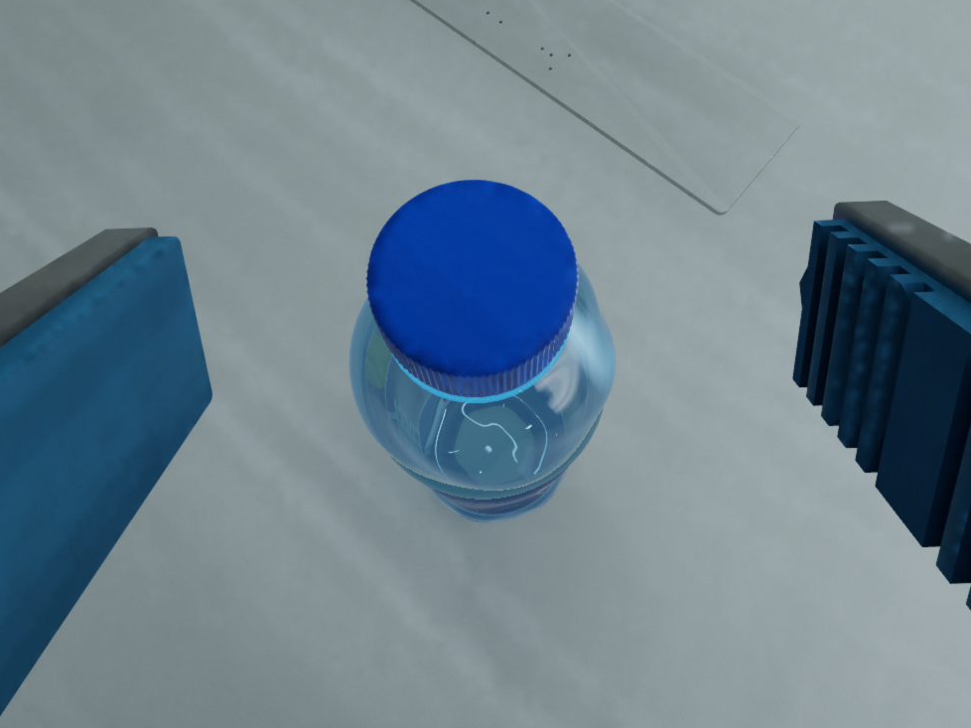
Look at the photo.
Q1. How far off is the surface at (351,71) from the hand's fingertips?
A1. roughly 14 in

